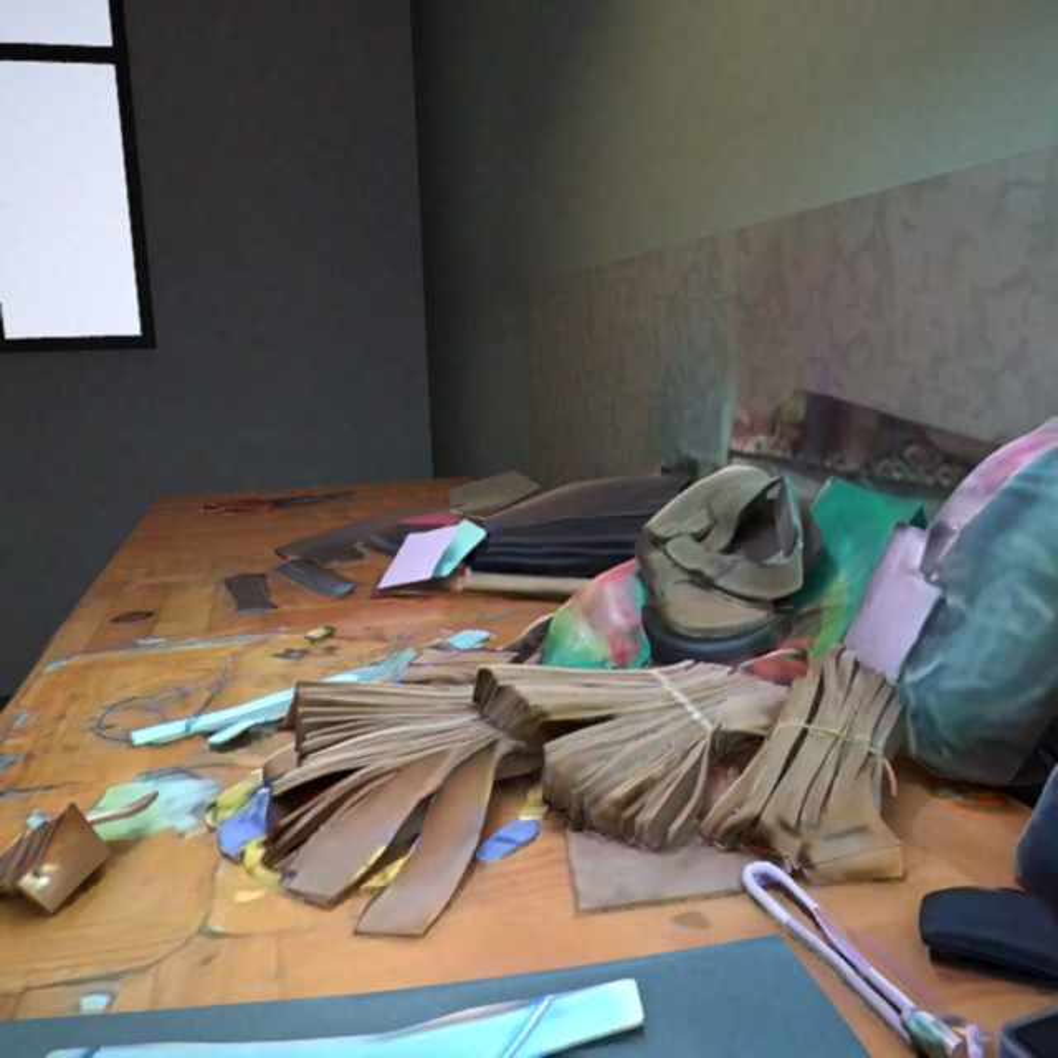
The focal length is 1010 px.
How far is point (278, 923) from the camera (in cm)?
44.2
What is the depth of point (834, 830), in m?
0.470
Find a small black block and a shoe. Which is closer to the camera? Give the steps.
Small black block: pixel (953, 936), depth ≈ 38.8 cm
Shoe: pixel (752, 554), depth ≈ 71.6 cm
Compare the depths: 38.8 < 71.6
Answer: small black block
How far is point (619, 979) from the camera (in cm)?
39.0
